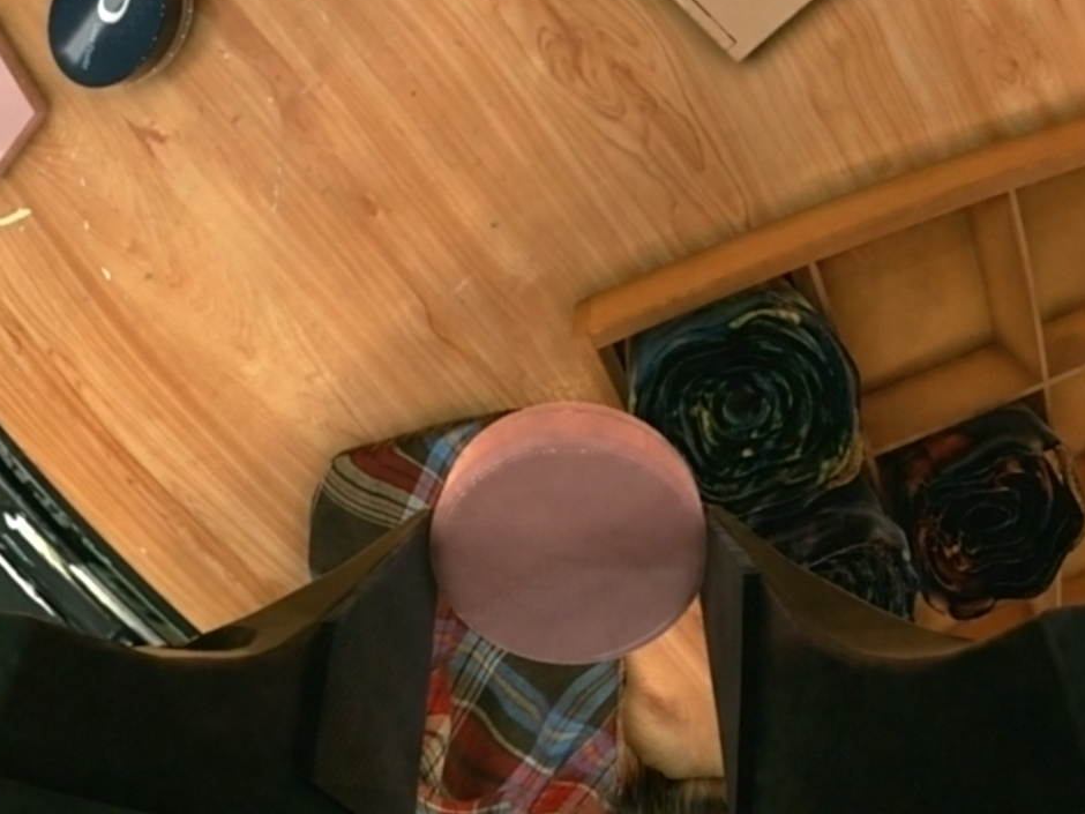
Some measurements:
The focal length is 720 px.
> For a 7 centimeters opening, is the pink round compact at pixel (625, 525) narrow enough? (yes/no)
Yes.
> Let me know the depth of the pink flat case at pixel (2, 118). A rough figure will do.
23 centimeters.
